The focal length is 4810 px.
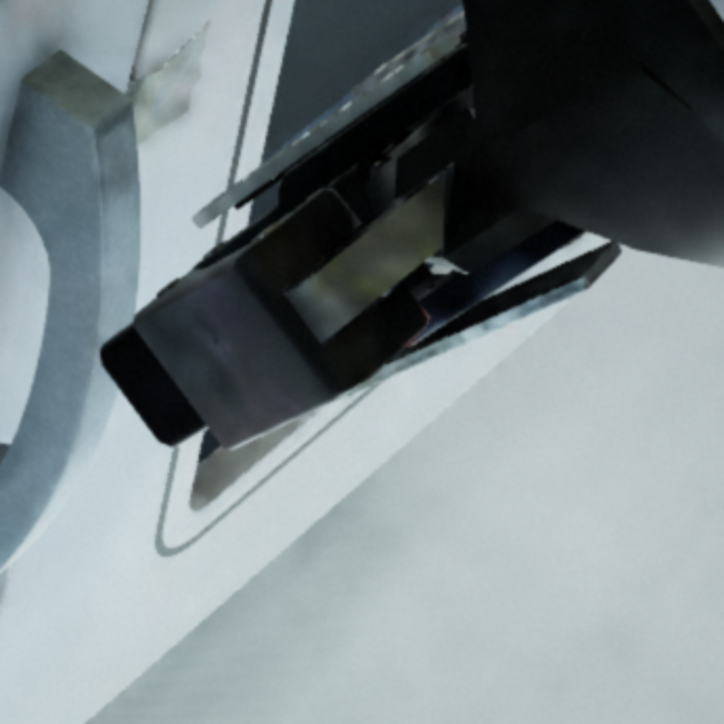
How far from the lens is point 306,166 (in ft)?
2.54

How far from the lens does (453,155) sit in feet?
2.42

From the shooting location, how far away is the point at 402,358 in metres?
0.79

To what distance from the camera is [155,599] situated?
3.494 ft

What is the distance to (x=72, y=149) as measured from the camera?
2.722 ft

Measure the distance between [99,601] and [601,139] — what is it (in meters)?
0.34

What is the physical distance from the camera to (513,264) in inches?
30.12

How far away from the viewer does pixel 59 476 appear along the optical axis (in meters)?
0.88

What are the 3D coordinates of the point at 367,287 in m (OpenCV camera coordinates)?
(0.001, -0.011, 0.734)

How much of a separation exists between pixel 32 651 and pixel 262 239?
0.993 feet

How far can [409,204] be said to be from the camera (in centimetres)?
73.9

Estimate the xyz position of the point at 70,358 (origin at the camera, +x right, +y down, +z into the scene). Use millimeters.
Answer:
(-52, -1, 859)

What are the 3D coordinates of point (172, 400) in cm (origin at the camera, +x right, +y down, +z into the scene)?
(-3.2, 0.7, 82.2)

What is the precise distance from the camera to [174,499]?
3.394 ft
